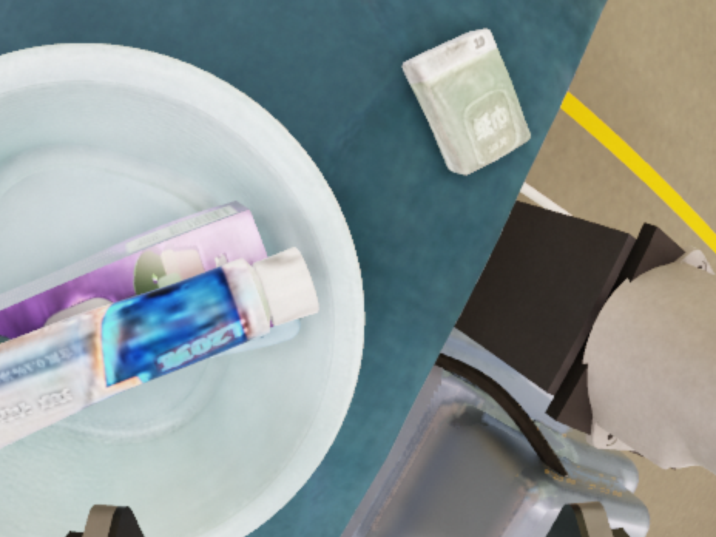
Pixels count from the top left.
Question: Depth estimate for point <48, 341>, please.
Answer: 215 millimeters.

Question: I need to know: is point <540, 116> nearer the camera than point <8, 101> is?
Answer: Nope.

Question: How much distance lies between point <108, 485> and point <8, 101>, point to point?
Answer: 212 millimeters.

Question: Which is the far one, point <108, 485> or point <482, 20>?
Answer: Point <482, 20>.

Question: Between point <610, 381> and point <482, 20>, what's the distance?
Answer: 270 millimeters.

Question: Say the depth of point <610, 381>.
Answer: 415 millimeters.

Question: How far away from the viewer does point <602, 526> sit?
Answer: 98 millimeters.

